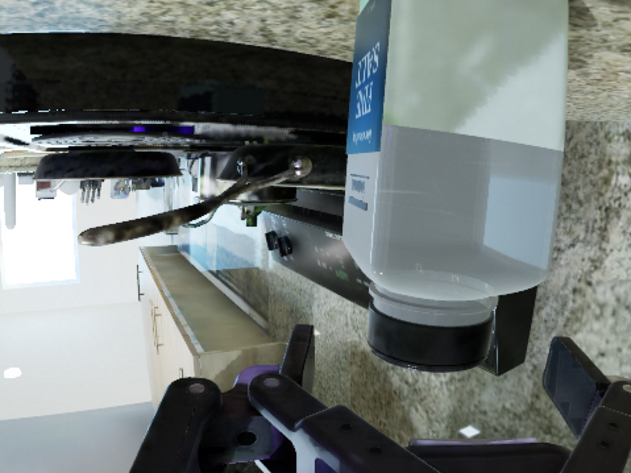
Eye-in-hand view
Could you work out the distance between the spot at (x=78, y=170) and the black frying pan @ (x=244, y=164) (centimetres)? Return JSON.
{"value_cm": 39.5}
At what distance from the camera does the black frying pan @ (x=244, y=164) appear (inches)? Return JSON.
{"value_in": 17.9}
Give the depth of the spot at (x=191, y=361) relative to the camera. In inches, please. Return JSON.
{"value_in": 46.0}
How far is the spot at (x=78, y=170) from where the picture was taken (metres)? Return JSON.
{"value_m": 0.678}
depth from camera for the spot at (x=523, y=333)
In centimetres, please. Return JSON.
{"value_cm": 54.0}
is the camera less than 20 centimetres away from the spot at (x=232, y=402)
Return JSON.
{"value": true}
